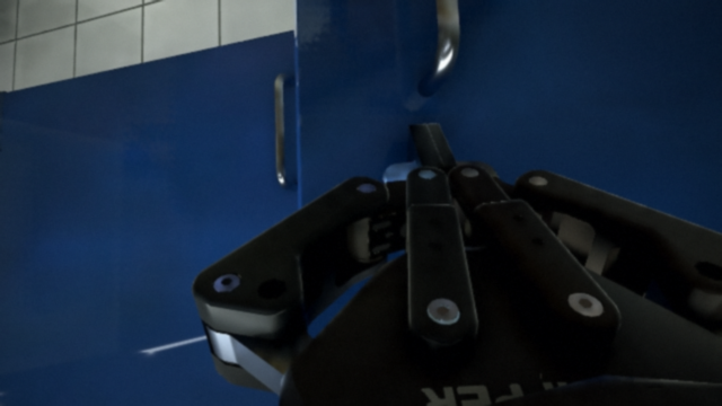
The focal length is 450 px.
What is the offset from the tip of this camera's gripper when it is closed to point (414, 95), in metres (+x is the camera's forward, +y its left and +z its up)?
(0.009, 0.002, 0.023)

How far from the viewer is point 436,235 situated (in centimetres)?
9.7

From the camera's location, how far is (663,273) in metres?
0.098

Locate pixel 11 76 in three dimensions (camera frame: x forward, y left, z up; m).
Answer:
(1.121, 0.875, 0.318)

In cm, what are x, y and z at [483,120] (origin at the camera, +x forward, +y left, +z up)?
(18.8, -5.1, 3.5)

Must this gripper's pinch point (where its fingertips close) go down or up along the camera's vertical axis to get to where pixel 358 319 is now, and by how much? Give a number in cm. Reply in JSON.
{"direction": "down", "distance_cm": 4.4}

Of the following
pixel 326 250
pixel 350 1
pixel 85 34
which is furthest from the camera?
pixel 85 34

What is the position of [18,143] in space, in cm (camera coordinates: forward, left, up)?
(54.5, 41.7, 7.2)

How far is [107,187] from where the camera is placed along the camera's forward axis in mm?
492

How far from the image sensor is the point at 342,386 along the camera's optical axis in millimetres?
75

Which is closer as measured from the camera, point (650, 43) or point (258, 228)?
point (650, 43)

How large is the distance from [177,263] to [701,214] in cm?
42.5

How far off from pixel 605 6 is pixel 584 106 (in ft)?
0.169

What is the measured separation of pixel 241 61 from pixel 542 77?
33.8 cm

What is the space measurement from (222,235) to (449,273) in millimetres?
384

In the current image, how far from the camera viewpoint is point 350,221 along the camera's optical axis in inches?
4.56

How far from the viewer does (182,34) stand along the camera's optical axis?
0.961 m

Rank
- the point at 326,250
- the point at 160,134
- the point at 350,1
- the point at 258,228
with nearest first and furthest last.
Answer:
1. the point at 326,250
2. the point at 350,1
3. the point at 258,228
4. the point at 160,134

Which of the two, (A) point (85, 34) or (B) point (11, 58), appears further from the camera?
(B) point (11, 58)

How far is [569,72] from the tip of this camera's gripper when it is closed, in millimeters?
82

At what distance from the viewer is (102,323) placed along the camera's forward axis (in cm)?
47.5

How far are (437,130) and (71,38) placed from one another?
1.212 meters

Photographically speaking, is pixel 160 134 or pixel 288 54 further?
pixel 160 134

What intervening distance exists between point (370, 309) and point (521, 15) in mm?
166

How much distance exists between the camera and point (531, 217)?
0.102m

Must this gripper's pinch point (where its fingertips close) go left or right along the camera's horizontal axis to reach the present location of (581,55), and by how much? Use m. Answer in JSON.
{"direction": "right", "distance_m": 0.075}

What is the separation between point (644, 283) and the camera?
0.117m
